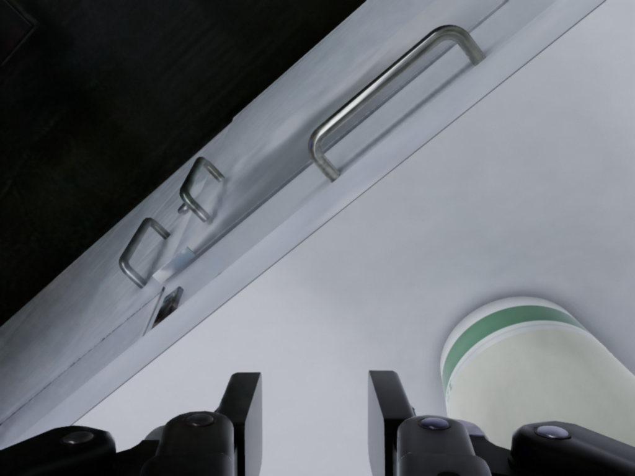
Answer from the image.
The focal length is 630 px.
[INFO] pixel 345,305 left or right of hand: Right.
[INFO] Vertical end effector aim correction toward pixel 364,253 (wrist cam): Up.
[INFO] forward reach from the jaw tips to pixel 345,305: 0.10 m.
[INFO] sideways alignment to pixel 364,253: 0.02 m right.
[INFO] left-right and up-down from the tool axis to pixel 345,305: 0.01 m right / 0.01 m up.
